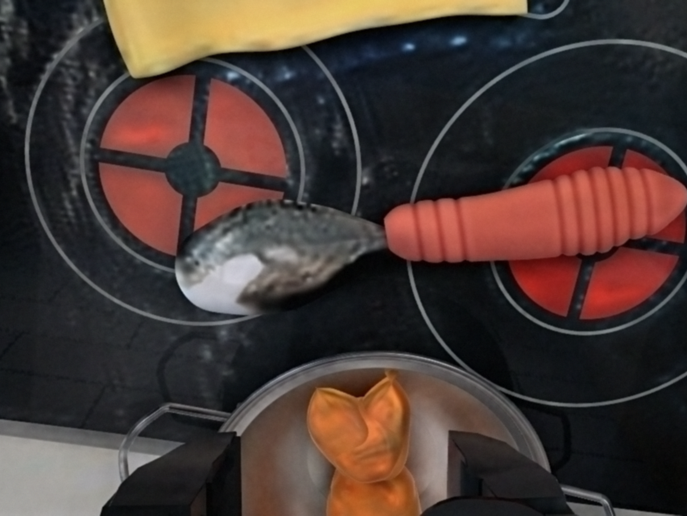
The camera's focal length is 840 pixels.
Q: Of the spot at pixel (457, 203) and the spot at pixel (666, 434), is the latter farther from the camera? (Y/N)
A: Y
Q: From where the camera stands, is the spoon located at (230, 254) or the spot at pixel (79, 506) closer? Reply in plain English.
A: Going with the spoon located at (230, 254).
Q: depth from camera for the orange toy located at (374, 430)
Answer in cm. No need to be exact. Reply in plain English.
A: The camera is 23cm from the orange toy located at (374, 430).
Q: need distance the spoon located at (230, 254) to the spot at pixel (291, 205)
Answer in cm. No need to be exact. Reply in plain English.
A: About 2cm, straight-line.
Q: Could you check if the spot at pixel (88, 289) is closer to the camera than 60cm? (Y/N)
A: Y
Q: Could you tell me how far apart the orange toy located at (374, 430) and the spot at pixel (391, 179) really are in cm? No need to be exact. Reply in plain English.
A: About 7cm apart.
